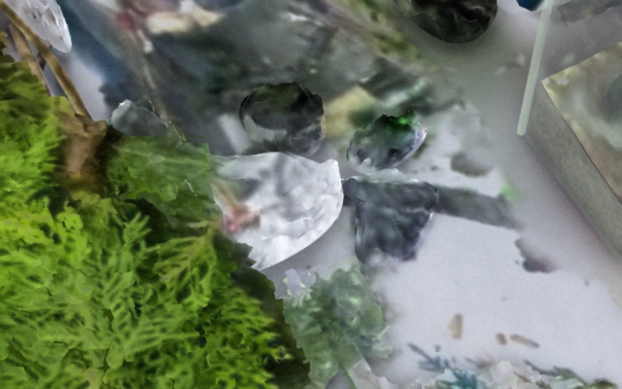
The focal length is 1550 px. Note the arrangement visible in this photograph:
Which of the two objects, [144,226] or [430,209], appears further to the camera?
[430,209]

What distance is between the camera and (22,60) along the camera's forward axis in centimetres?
66.4

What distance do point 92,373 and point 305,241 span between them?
0.116 m

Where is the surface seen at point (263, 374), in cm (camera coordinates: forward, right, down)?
(58.6, -1.8, 6.8)

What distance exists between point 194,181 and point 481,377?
0.459 ft

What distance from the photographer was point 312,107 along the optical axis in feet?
2.261

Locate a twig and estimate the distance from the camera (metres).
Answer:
(67,84), 0.691 metres

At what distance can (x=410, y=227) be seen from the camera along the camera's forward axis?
662 mm

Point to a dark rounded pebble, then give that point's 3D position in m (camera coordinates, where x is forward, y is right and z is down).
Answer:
(296, 110), at (0.687, -0.006, -0.037)

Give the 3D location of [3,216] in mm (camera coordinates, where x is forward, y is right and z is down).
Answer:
(597, -119, 8)

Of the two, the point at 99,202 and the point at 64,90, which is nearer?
the point at 99,202

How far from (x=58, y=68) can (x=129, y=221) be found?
4.91 inches

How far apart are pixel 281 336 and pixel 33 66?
18.5 centimetres

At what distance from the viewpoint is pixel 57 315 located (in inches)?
22.83

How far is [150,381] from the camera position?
56.7cm

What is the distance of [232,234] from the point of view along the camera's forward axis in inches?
25.18

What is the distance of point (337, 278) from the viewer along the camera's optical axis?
2.123 feet

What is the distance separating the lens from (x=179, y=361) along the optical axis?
0.580 meters
